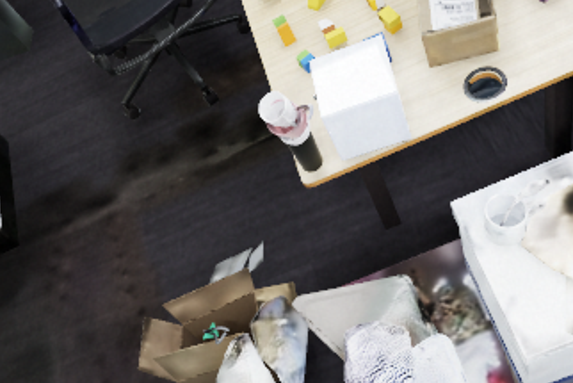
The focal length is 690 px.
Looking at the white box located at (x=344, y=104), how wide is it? 16 cm.
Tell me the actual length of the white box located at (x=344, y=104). 23 cm.
